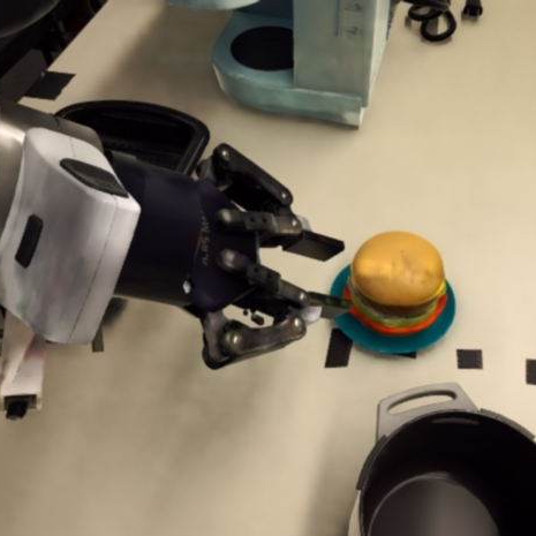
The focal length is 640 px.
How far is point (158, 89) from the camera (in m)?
0.688
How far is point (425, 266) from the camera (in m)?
0.458
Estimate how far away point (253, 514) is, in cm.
40.1
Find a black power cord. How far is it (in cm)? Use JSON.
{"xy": [435, 5], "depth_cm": 72.2}
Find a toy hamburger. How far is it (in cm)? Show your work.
Location: (390, 281)
Edges: (384, 335), (412, 232)
Size in pixels = √((412 − 384)² + (335 − 232)²) = 107 px
True size ≈ 7.9 cm
Depth = focal length × true size ÷ size in pixels = 640 × 7.9 ÷ 107 = 47.3 cm
